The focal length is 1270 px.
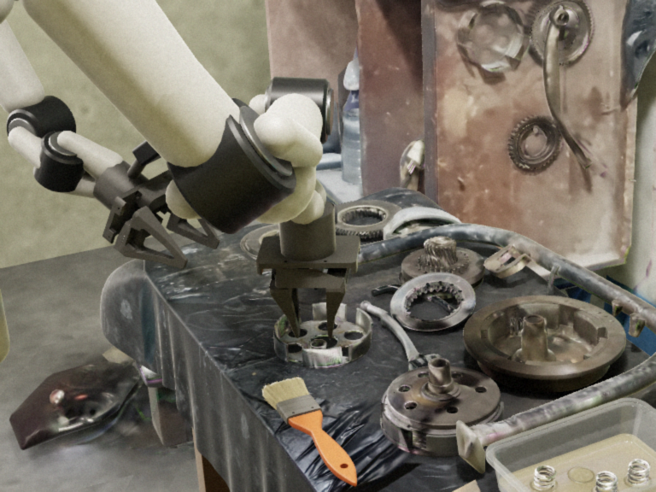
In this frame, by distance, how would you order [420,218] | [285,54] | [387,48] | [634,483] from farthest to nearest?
[285,54], [387,48], [420,218], [634,483]

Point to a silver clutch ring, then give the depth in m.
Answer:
(421, 284), 1.450 m

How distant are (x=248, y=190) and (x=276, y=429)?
38.2 cm

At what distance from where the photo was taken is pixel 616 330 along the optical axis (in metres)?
1.314

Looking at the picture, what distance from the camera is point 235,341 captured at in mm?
1404

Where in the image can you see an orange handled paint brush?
(296, 407)

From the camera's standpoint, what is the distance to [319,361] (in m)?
1.337

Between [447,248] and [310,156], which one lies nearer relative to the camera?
[310,156]

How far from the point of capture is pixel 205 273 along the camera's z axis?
1561mm

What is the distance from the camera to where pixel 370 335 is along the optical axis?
53.67 inches

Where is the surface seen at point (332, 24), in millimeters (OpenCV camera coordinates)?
(10, -472, 2707)

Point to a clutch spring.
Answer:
(631,470)

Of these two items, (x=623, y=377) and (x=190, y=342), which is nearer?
(x=623, y=377)

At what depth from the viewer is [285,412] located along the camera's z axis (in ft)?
4.082

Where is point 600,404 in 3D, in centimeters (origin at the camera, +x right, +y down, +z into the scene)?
(25.6, 14.9, 119.2)

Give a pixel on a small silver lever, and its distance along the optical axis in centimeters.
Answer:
[410, 348], 134.1 centimeters

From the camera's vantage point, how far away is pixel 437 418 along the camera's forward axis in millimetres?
1186

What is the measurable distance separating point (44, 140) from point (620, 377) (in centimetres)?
69.8

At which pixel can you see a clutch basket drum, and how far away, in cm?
(448, 397), 120.9 cm

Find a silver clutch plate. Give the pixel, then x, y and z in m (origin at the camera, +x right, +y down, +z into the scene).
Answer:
[359, 346], at (0.033, 0.106, 1.347)

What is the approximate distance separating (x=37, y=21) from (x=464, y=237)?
766 millimetres

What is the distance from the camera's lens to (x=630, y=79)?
6.473ft

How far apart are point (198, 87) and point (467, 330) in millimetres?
522
